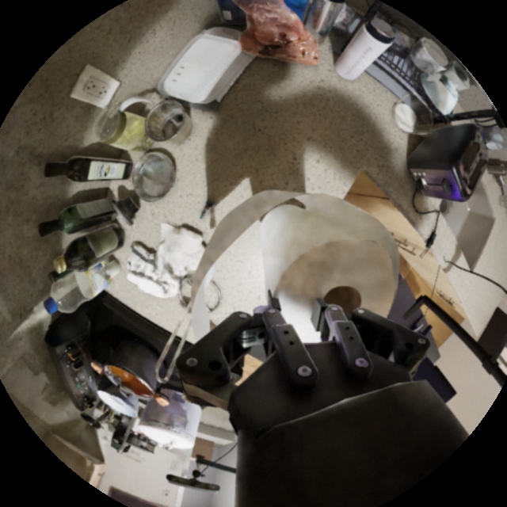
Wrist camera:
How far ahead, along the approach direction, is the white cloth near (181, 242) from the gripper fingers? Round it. around 0.31 m
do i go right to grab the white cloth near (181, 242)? nope
